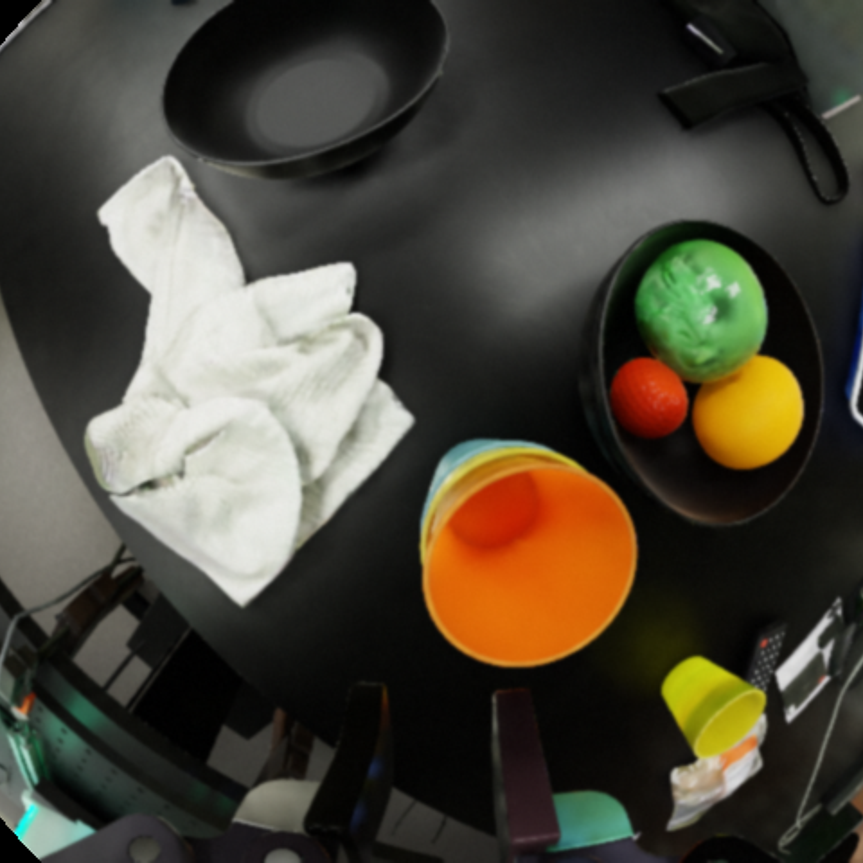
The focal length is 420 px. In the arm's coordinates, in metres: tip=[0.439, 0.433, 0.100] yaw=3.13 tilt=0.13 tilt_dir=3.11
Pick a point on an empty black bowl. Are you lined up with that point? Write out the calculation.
Empty black bowl: at (263, 114)
Going straight down, the gripper lands at: (426, 594)
Offset right in the image: about -0.108 m
Offset up in the image: about 0.256 m
Image right, in the arm's axes = (cos(yaw), sin(yaw)) = (cos(3.13), sin(3.13)) = (-1.000, 0.012)
Image up, in the arm's axes = (-sin(yaw), cos(yaw)) = (-0.012, -1.000)
Move = offset right * image right + offset up * image up = -0.108 * (-1.000, 0.012) + 0.256 * (-0.012, -1.000) = (0.105, -0.257) m
Goal = tip + move = (0.439, 0.433) + (0.105, -0.257) = (0.544, 0.176) m
Distance to move = sqrt(0.105^2 + (-0.257)^2) = 0.278 m
Lined up (within 0.02 m)? 0.278 >= 0.02, so no
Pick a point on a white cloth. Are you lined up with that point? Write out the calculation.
White cloth: at (231, 385)
Going straight down, the gripper lands at: (426, 594)
Offset right in the image: about -0.103 m
Offset up in the image: about 0.068 m
Image right, in the arm's axes = (cos(yaw), sin(yaw)) = (cos(3.13), sin(3.13)) = (-1.000, 0.012)
Image up, in the arm's axes = (-sin(yaw), cos(yaw)) = (-0.012, -1.000)
Move = offset right * image right + offset up * image up = -0.103 * (-1.000, 0.012) + 0.068 * (-0.012, -1.000) = (0.102, -0.069) m
Goal = tip + move = (0.439, 0.433) + (0.102, -0.069) = (0.541, 0.364) m
Distance to move = sqrt(0.102^2 + (-0.069)^2) = 0.123 m
Lined up (within 0.02 m)? 0.123 >= 0.02, so no
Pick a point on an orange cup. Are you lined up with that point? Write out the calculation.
Orange cup: at (556, 525)
Going straight down, the gripper lands at: (426, 594)
Offset right in the image: about 0.066 m
Offset up in the image: about -0.002 m
Image right, in the arm's axes = (cos(yaw), sin(yaw)) = (cos(3.13), sin(3.13)) = (-1.000, 0.012)
Image up, in the arm's axes = (-sin(yaw), cos(yaw)) = (-0.012, -1.000)
Move = offset right * image right + offset up * image up = 0.066 * (-1.000, 0.012) + (-0.002) * (-0.012, -1.000) = (-0.066, 0.003) m
Goal = tip + move = (0.439, 0.433) + (-0.066, 0.003) = (0.373, 0.436) m
Distance to move = sqrt((-0.066)^2 + 0.003^2) = 0.066 m
Lined up (within 0.02 m)? 0.066 >= 0.02, so no
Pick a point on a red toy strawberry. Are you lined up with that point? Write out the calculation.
Red toy strawberry: at (635, 392)
Going straight down, the gripper lands at: (426, 594)
Offset right in the image: about 0.111 m
Offset up in the image: about 0.063 m
Image right, in the arm's axes = (cos(yaw), sin(yaw)) = (cos(3.13), sin(3.13)) = (-1.000, 0.012)
Image up, in the arm's axes = (-sin(yaw), cos(yaw)) = (-0.012, -1.000)
Move = offset right * image right + offset up * image up = 0.111 * (-1.000, 0.012) + 0.063 * (-0.012, -1.000) = (-0.112, -0.062) m
Goal = tip + move = (0.439, 0.433) + (-0.112, -0.062) = (0.327, 0.371) m
Distance to move = sqrt((-0.112)^2 + (-0.062)^2) = 0.128 m
Lined up (within 0.02 m)? 0.128 >= 0.02, so no
